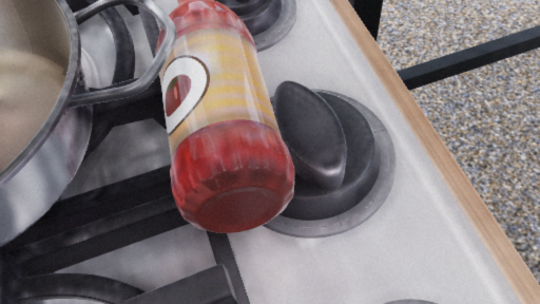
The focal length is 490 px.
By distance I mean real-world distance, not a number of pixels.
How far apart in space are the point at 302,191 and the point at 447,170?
61 millimetres

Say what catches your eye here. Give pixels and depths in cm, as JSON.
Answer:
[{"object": "red bottle", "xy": [249, 170], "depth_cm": 12.1}]

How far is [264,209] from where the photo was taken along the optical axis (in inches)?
5.28

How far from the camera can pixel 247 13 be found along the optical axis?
19.7 centimetres

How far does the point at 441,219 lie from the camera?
0.157 meters

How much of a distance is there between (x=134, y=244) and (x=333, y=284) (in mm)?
65

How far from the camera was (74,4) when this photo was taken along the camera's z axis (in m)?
0.201

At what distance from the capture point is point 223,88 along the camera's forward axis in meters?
0.136

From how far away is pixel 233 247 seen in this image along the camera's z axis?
0.515 feet

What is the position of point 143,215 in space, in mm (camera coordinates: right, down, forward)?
(-39, 20, 151)

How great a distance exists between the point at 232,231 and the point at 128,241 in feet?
0.132

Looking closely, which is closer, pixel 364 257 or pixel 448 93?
pixel 364 257

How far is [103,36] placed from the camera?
0.693 ft

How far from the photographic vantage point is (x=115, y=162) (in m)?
0.177

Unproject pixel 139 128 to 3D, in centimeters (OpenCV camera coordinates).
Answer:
(-4.9, -0.9, 18.4)

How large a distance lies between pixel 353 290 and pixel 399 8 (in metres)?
0.909

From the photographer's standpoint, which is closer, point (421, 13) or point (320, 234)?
point (320, 234)

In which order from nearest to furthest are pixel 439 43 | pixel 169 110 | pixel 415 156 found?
pixel 169 110
pixel 415 156
pixel 439 43
